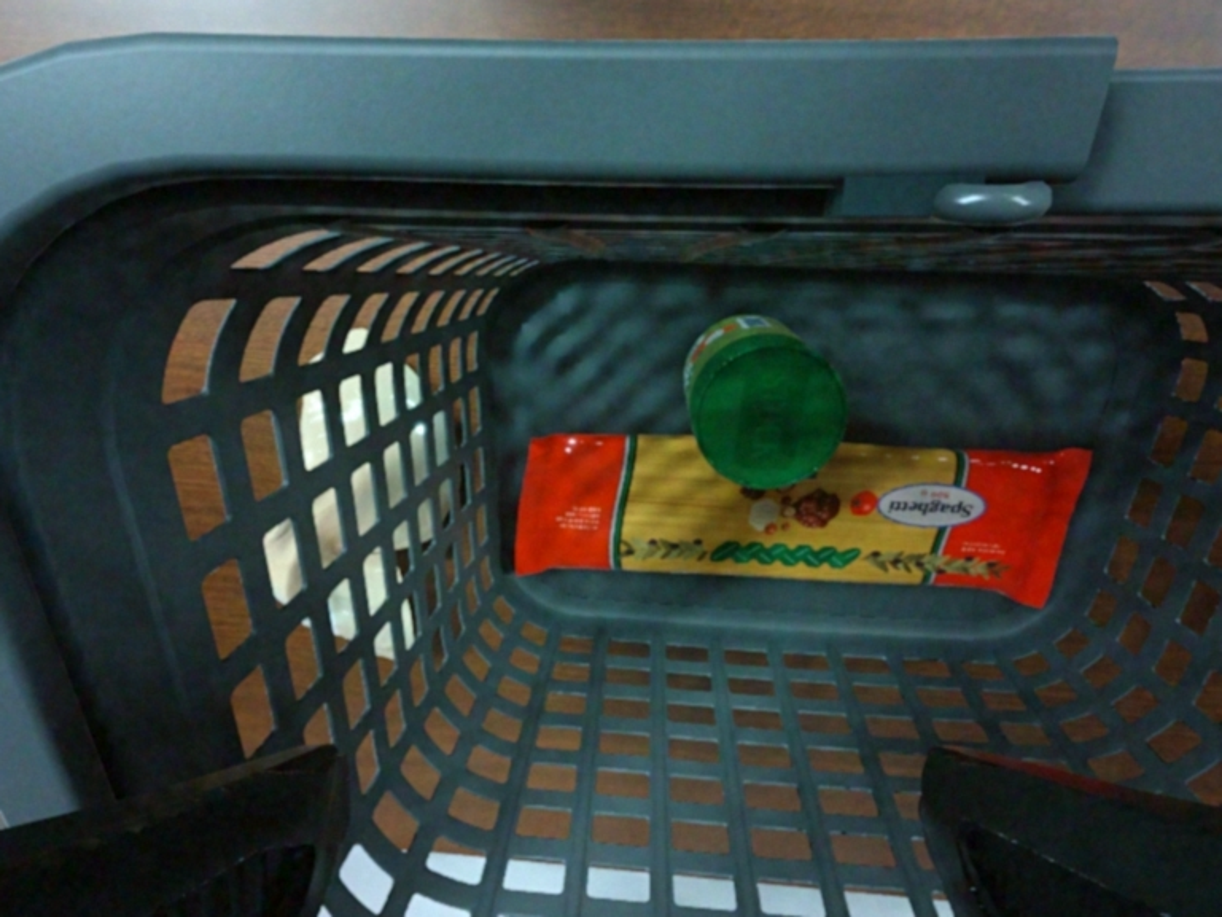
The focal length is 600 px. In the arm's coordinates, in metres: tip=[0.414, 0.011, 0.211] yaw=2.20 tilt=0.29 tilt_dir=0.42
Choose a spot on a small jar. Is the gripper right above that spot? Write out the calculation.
Small jar: at (719, 330)
Going straight down, the gripper lands at: (645, 386)
Error right in the image ≈ 0.037 m
Error up in the image ≈ 0.037 m
Image right, in the arm's axes = (cos(yaw), sin(yaw)) = (cos(2.20), sin(2.20)) = (-0.589, 0.808)
Image up, in the arm's axes = (-sin(yaw), cos(yaw)) = (-0.808, -0.589)
Move = error right × image right + error up × image up = 0.037 × (-0.589, 0.808) + 0.037 × (-0.808, -0.589) = (-0.052, 0.008) m
New position = tip + move = (0.414, 0.011) + (-0.052, 0.008) = (0.362, 0.019) m
Distance to move = √((-0.052)² + 0.008²) = 0.053 m
Lined up (within 0.02 m)? 0.053 ≥ 0.02, so no
